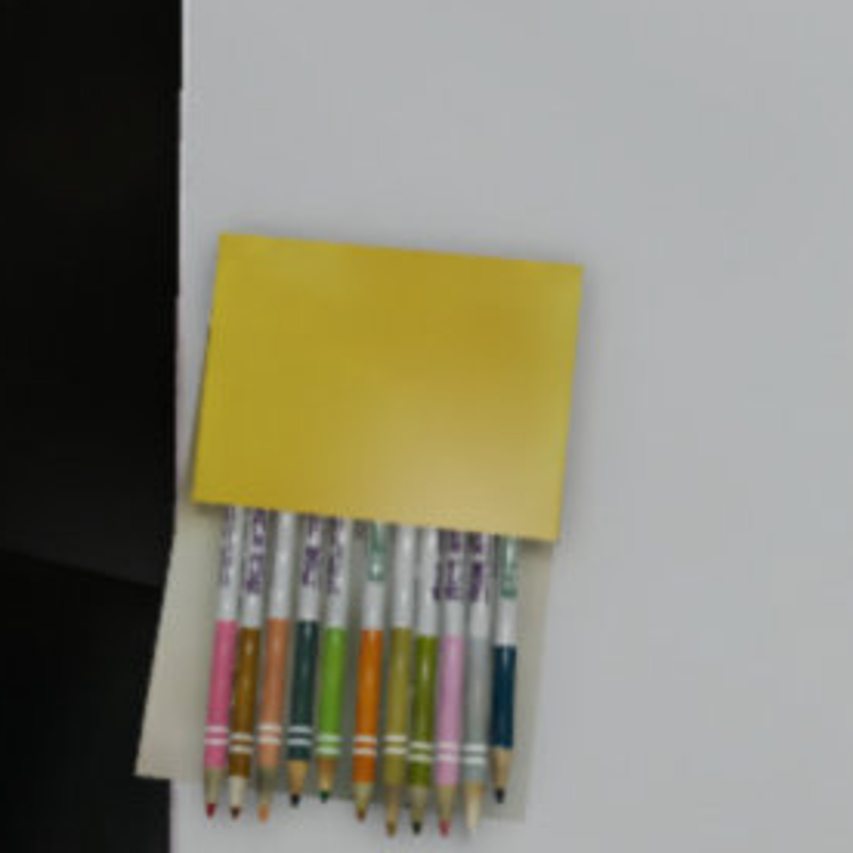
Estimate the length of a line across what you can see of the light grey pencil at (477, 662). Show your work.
Physical span ~ 9.6 cm
Edge pixels: (471, 843), (483, 531)
Span in pixels = sqrt((483 - 471)**2 + (843 - 531)**2) = 312 px
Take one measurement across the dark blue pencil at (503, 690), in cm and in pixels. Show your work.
Physical span ~ 8.3 cm
Edge pixels: (499, 802), (509, 534)
Span in pixels = sqrt((509 - 499)**2 + (802 - 534)**2) = 268 px
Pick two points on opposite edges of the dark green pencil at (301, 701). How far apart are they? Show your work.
Physical span ~ 9.2 cm
Edge pixels: (294, 806), (315, 513)
Span in pixels = sqrt((315 - 294)**2 + (806 - 513)**2) = 294 px
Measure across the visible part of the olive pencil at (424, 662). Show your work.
Physical span ~ 9.5 cm
Edge pixels: (416, 833), (431, 528)
Span in pixels = sqrt((431 - 416)**2 + (833 - 528)**2) = 305 px
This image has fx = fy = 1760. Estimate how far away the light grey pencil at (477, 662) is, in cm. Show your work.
Depth = focal length * physical span / span in pixels = 1760 * 9.6 / 312 = 54.2 cm
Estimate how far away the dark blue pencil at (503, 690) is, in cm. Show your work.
Depth = focal length * physical span / span in pixels = 1760 * 8.3 / 268 = 54.5 cm
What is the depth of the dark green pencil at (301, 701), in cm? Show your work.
Depth = focal length * physical span / span in pixels = 1760 * 9.2 / 294 = 55.1 cm
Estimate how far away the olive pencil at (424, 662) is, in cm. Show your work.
Depth = focal length * physical span / span in pixels = 1760 * 9.5 / 305 = 54.8 cm
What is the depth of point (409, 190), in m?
0.609
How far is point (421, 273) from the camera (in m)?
0.588
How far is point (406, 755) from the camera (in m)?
0.541
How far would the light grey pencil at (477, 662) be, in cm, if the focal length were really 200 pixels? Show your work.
Depth = focal length * physical span / span in pixels = 200 * 9.6 / 312 = 6.2 cm
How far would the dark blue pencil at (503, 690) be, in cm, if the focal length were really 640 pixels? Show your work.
Depth = focal length * physical span / span in pixels = 640 * 8.3 / 268 = 19.8 cm
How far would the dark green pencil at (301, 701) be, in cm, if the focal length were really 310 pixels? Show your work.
Depth = focal length * physical span / span in pixels = 310 * 9.2 / 294 = 9.7 cm
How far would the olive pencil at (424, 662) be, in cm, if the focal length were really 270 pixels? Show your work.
Depth = focal length * physical span / span in pixels = 270 * 9.5 / 305 = 8.4 cm
